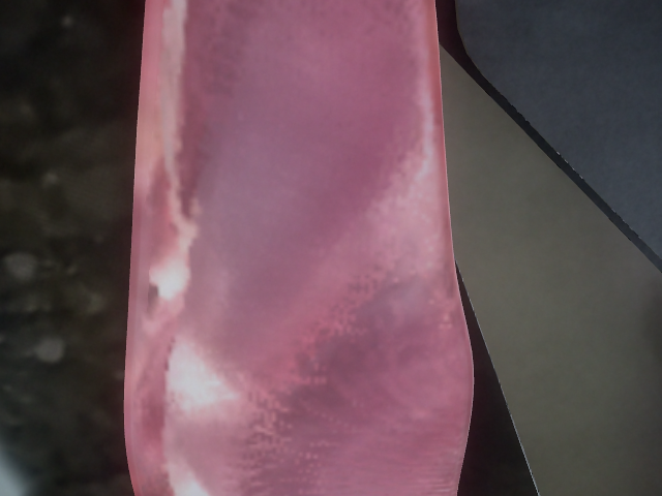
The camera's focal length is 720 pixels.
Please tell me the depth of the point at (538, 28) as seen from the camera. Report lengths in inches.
20.5 in.
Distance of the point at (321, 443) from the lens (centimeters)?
16.6 cm.
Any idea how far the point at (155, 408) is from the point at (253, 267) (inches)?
1.7 in.
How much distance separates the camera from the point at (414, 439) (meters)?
0.167 m.
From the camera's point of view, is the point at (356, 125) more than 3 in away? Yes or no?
Yes.
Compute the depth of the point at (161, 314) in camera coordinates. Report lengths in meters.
0.154 m.
